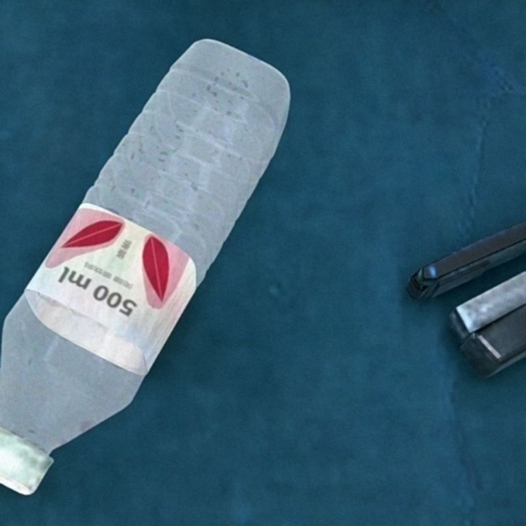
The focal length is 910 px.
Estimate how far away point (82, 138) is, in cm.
47.1
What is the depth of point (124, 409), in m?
0.418
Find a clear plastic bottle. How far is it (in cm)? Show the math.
Pixel: (209, 151)
Edge pixels: (76, 211), (199, 284)
Apparent size = sqrt((199 - 76)**2 + (284 - 211)**2) = 143 px
True size ~ 6.5 cm
Depth = focal length * true size / apparent size = 910 * 6.5 / 143 = 41.4 cm
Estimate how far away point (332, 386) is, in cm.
42.9
